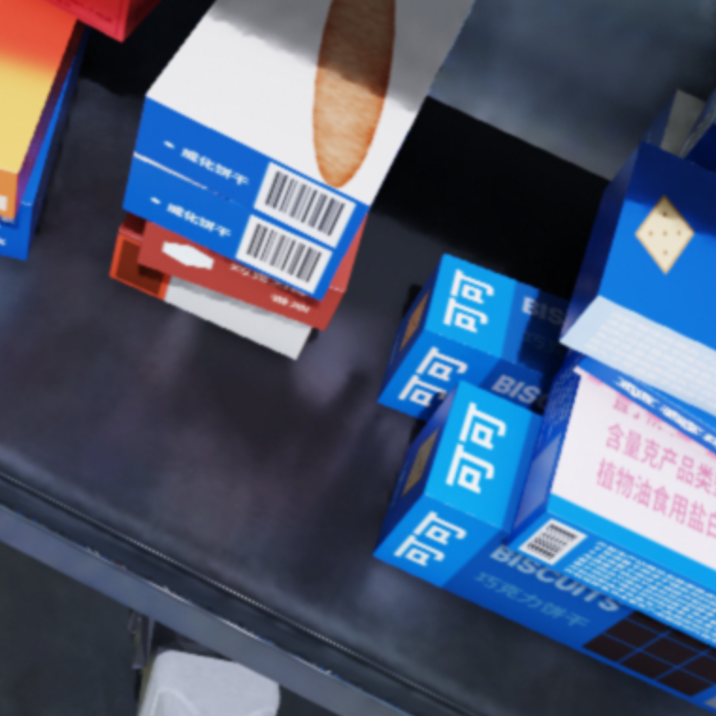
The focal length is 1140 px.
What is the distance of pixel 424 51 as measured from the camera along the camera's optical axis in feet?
1.337

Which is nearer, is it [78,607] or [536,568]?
[536,568]

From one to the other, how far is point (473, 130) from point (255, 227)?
8.21 inches

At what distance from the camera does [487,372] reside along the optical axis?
43.2cm

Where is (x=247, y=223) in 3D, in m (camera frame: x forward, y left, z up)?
(0.389, 0.038, 0.046)

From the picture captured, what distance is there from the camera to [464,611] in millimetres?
430

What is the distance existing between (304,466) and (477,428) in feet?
0.241

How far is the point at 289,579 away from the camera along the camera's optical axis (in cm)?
41.5

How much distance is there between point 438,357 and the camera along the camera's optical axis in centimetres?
43.2

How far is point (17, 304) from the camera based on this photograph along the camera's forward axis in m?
0.439

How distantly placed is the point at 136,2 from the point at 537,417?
21.7 cm

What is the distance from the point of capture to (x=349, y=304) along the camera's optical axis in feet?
1.600

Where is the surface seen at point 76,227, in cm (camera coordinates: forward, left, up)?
(46.6, 11.7, 5.5)

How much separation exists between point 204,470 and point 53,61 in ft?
0.546

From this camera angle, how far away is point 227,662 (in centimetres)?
58.7
